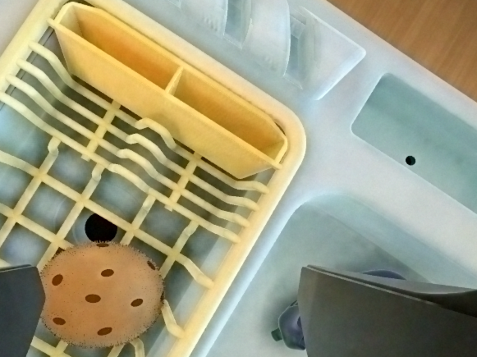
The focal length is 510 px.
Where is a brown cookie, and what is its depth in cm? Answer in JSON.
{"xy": [112, 282], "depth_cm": 23.4}
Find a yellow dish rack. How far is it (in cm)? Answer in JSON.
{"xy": [227, 103], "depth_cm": 22.7}
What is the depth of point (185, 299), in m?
0.26
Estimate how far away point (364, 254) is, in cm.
29.2
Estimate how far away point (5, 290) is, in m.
0.10
